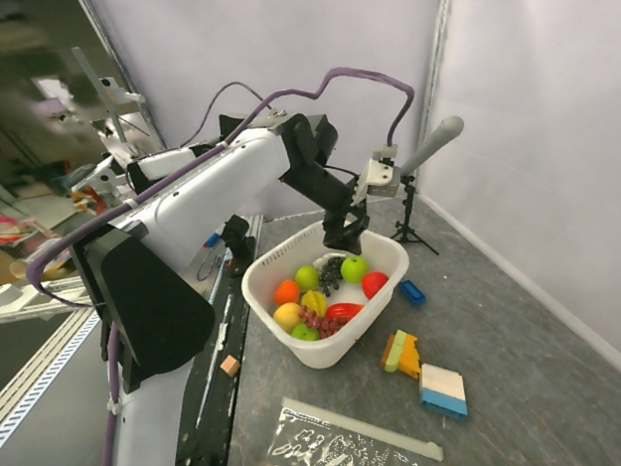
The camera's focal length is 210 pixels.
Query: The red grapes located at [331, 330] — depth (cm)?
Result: Roughly 48.1 cm from the viewpoint.
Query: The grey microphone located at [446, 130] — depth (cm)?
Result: Roughly 46.6 cm from the viewpoint.
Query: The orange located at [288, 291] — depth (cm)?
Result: Roughly 53.9 cm from the viewpoint.
